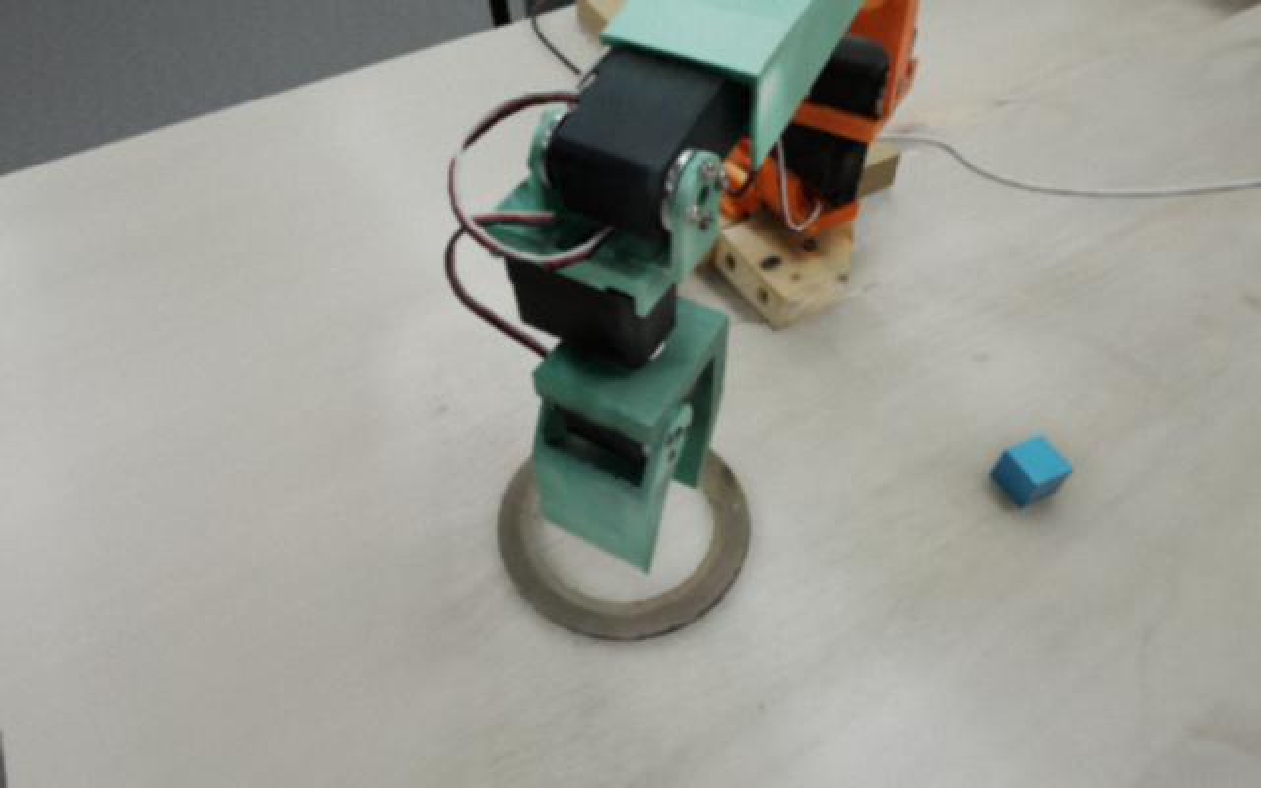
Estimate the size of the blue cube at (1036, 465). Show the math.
Real size ≈ 2.7 cm
Opposite edges: (1007, 495), (1054, 448)
Apparent size = √((1054 - 1007)² + (495 - 448)²) = 66 px
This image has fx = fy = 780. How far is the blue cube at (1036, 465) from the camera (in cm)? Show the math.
Distance from the camera = focal length · real size / apparent size = 780 · 2.7 / 66 = 31.9 cm
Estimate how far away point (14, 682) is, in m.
0.289
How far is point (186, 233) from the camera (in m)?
0.455
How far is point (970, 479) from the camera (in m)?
0.337
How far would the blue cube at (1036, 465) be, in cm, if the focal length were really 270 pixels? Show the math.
Distance from the camera = focal length · real size / apparent size = 270 · 2.7 / 66 = 11.0 cm
